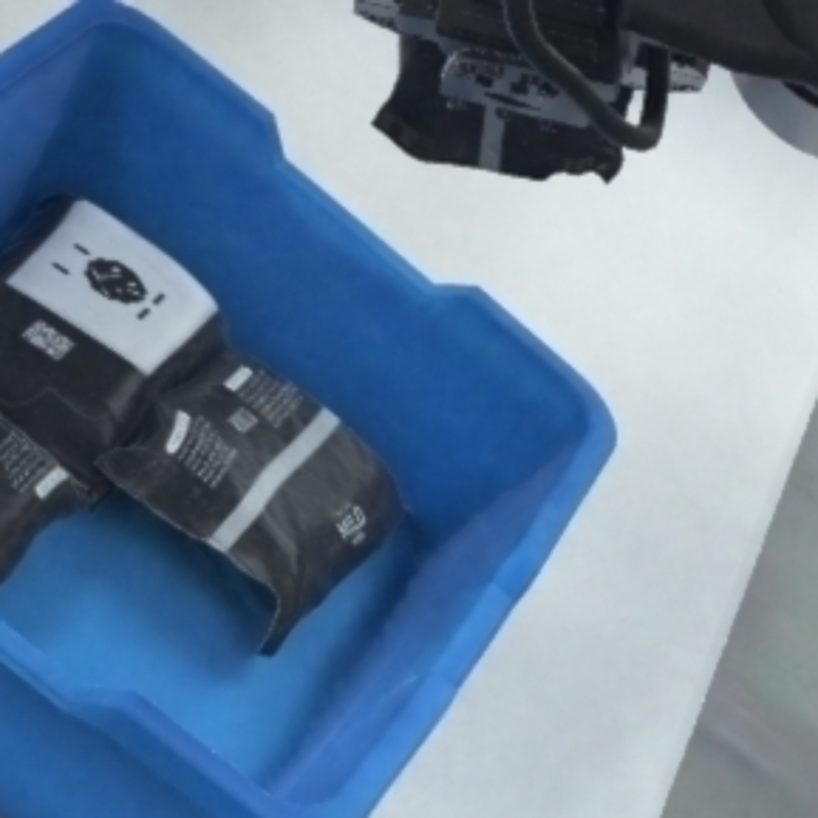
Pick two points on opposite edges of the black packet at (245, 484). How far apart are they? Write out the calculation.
Real size ≈ 8.5 cm
Endpoints: (157, 396), (342, 581)
Size in the image = √((342 - 157)² + (581 - 396)²) = 262 px
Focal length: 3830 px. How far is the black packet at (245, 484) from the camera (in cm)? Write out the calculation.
Distance = focal length · real size / size in the image = 3830 · 8.5 / 262 = 124.3 cm
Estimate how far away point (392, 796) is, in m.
1.225
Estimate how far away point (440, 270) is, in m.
1.472
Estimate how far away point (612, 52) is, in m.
0.985
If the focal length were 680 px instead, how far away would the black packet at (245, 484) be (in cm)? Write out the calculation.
Distance = focal length · real size / size in the image = 680 · 8.5 / 262 = 22.1 cm
